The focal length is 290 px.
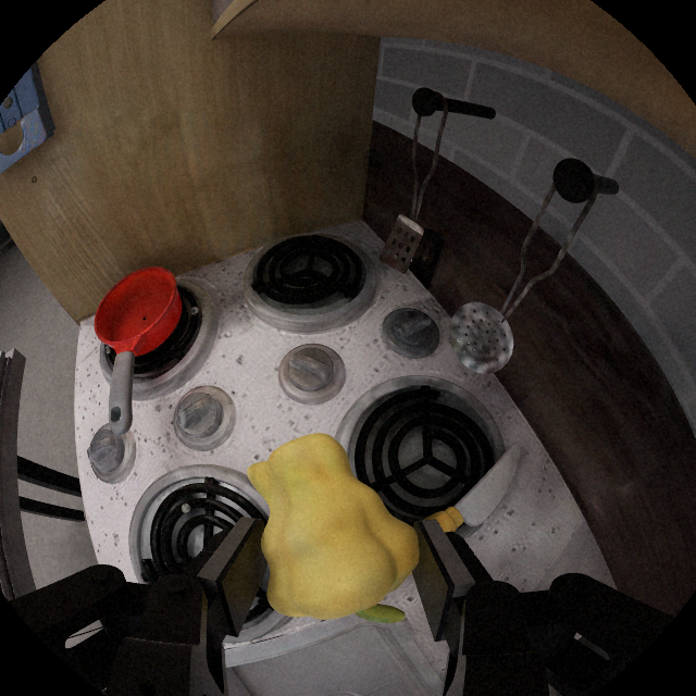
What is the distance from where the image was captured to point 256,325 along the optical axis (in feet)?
0.84

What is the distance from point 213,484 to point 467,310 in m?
0.20

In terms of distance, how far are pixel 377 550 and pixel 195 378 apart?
0.692 feet

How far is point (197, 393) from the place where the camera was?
0.670 feet

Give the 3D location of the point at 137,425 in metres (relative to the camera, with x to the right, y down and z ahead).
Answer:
(-0.176, 0.065, 0.195)

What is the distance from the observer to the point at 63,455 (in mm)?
647

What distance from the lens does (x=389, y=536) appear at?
0.07 m

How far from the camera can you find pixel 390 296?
0.931ft

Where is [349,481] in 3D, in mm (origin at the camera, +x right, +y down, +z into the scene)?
(0, 40, 81)

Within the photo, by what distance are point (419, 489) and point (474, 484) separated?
0.04m

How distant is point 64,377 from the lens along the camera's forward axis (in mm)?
804

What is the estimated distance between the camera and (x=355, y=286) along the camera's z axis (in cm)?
26.3

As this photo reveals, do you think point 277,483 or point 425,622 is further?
point 425,622

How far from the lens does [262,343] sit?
0.806 ft

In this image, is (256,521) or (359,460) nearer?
(256,521)

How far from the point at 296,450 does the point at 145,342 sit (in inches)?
7.34

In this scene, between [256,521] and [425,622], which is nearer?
[256,521]
